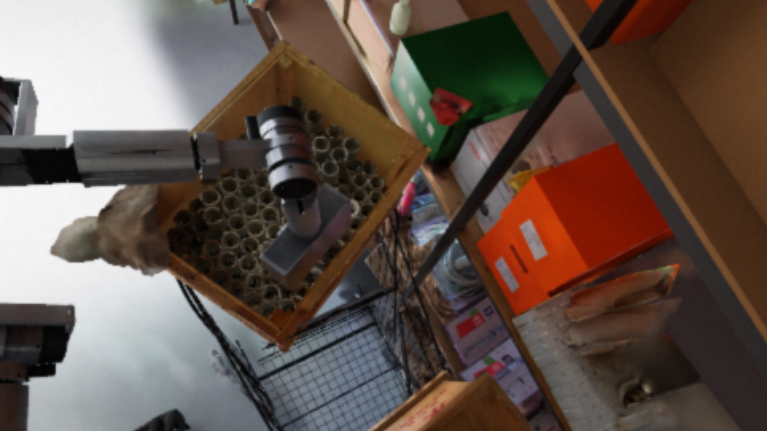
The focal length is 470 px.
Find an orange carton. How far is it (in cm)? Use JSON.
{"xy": [565, 209], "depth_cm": 65.5}
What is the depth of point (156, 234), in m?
0.68
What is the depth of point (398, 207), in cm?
135.2
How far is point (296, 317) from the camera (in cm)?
71.7
